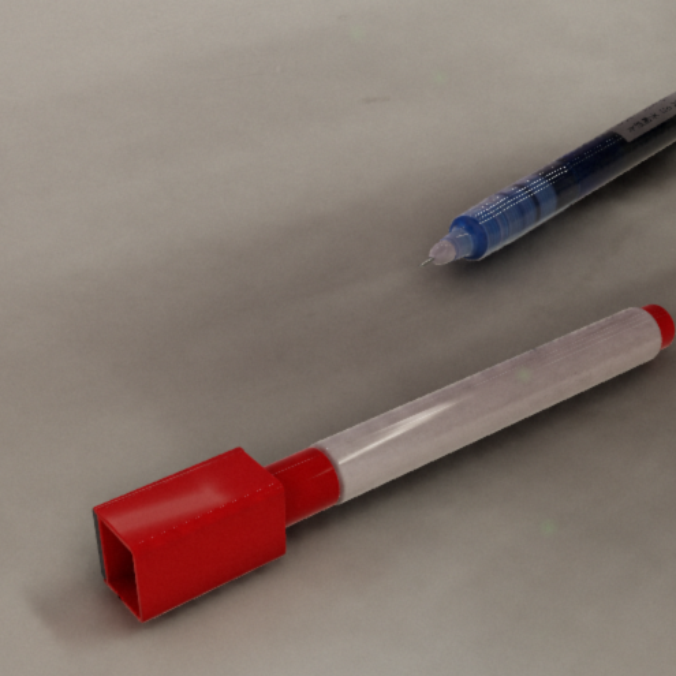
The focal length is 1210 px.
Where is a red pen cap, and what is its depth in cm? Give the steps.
Pixel: (243, 501)
Edge pixels: (101, 573), (331, 463)
Size in pixels = √((331 − 101)² + (573 − 463)²) = 255 px
True size ≈ 3.6 cm
Depth = focal length × true size / size in pixels = 1210 × 3.6 / 255 = 17.1 cm
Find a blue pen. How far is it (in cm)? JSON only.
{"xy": [624, 142], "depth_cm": 26.1}
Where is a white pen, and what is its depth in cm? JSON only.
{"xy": [407, 433], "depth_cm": 17.7}
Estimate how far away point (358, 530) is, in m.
0.17
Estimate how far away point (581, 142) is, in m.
0.28
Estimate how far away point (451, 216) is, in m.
0.26
